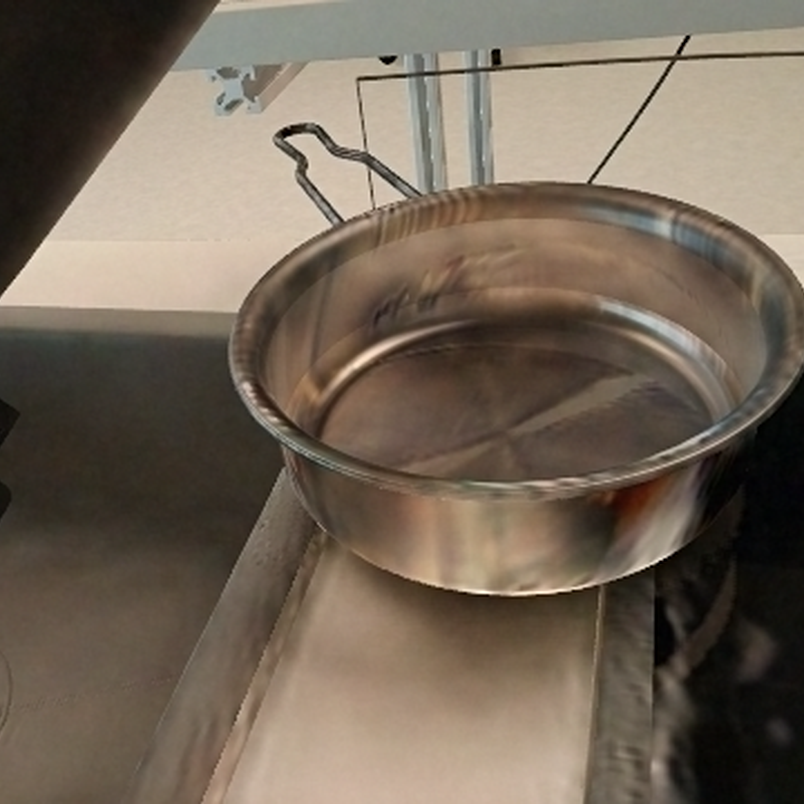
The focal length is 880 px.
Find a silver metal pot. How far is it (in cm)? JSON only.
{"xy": [458, 347], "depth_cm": 19.8}
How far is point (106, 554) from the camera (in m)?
0.269
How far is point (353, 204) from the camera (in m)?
1.897
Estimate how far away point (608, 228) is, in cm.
18.4
